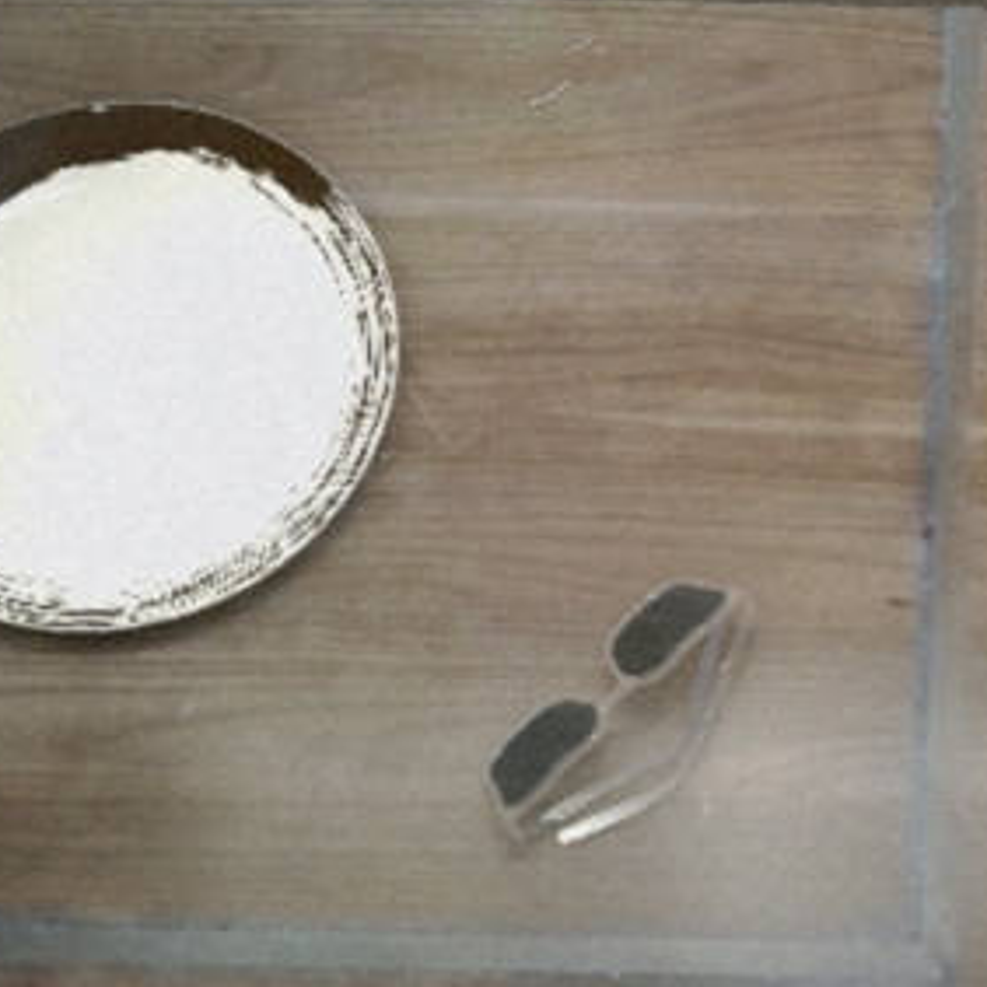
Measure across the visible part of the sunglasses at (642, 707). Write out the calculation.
Real size ≈ 14.3 cm
Edges: (514, 836), (752, 598)
Size in the image = √((752 − 514)² + (836 − 598)²) = 337 px
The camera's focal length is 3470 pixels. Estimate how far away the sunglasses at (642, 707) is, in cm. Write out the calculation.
Distance from the camera = focal length × real size ÷ size in the image = 3470 × 14.3 ÷ 337 = 147.2 cm
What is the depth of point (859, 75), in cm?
162.4
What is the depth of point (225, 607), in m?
1.516
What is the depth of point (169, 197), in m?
1.600
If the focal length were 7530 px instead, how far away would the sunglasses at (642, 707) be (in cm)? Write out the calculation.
Distance from the camera = focal length × real size ÷ size in the image = 7530 × 14.3 ÷ 337 = 319.5 cm
